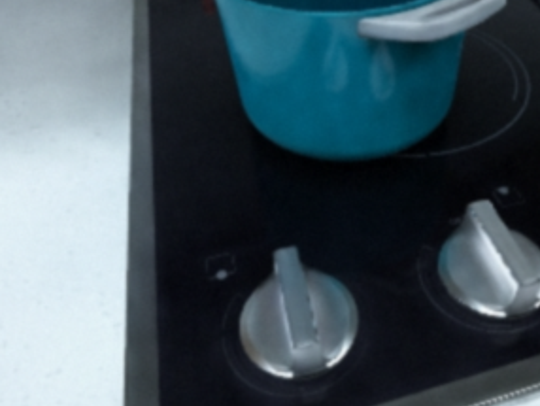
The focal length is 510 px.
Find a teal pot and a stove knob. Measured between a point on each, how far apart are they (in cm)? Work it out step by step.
Teal pot: at (301, 0), depth ≈ 28.5 cm
Stove knob: at (278, 316), depth ≈ 17.7 cm
Gap across the image ≈ 14.5 cm
Depth gap = 28.5 − 17.7 = 10.8 cm
Total distance = √(gap across the image² + depth gap²) = √(14.5² + 10.8²) = 18.1 cm
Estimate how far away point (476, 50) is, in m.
0.312
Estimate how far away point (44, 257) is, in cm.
21.4
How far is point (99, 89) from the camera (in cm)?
30.2
